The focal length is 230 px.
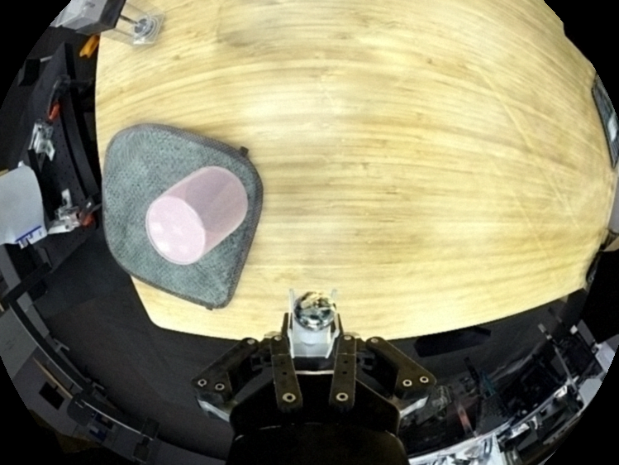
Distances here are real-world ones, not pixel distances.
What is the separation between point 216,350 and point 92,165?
1571 mm

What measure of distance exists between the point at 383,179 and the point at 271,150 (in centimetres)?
11.2

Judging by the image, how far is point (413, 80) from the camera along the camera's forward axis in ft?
0.56

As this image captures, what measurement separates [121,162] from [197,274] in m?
0.17

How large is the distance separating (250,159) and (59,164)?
467 millimetres

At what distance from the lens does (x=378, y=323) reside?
29.4 centimetres

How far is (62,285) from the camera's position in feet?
1.31

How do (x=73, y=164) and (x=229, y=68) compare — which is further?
(x=73, y=164)

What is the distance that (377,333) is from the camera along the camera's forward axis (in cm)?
30.2

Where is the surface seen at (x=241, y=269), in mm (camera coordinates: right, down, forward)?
(-79, 43, 257)

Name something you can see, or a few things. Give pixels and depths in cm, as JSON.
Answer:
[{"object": "pink cup", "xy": [202, 218], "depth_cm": 14.4}]

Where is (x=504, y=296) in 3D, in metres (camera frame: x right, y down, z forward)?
(0.338, 0.111, 0.282)

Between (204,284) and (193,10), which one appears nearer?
(193,10)

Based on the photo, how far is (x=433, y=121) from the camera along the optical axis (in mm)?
188

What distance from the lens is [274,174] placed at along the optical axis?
0.21 metres

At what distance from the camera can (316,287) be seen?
0.27 metres

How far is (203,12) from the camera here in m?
0.14

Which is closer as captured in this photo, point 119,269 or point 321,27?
point 321,27
